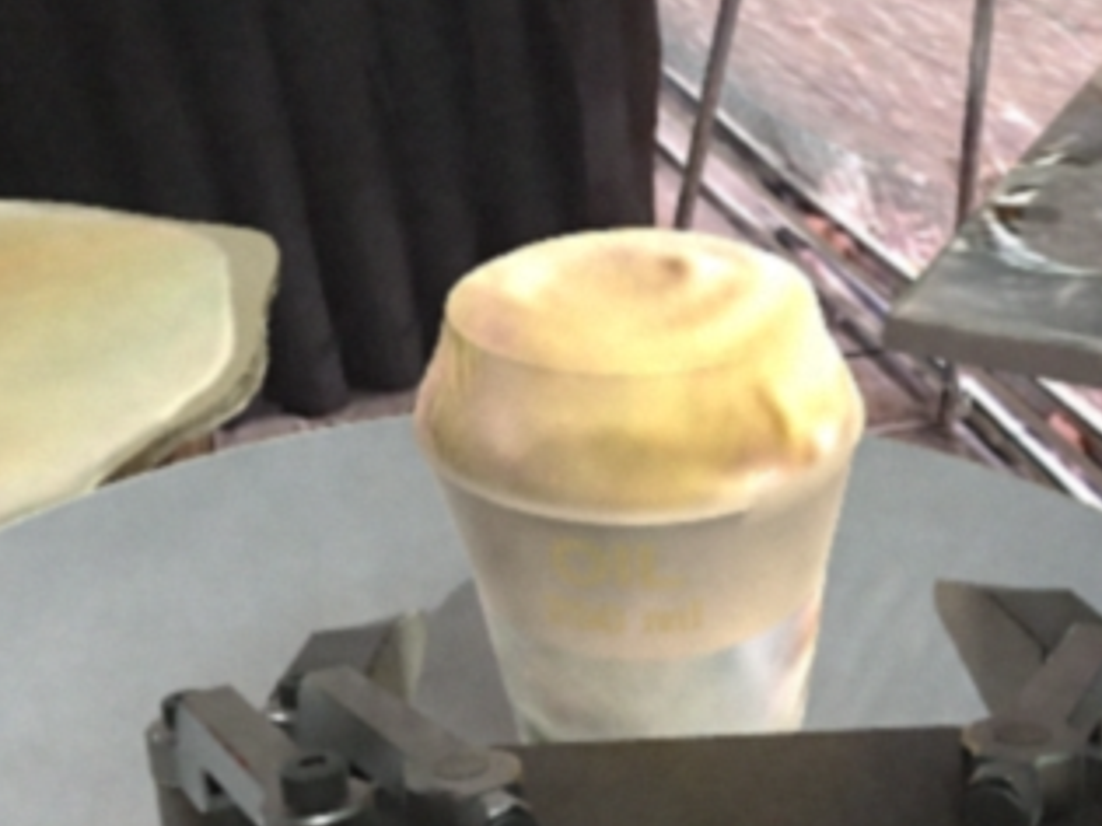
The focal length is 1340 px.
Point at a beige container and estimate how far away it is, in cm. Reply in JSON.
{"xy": [638, 568], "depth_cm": 20.9}
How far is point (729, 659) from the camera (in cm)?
22.7
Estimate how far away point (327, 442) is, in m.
0.385
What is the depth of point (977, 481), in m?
0.350
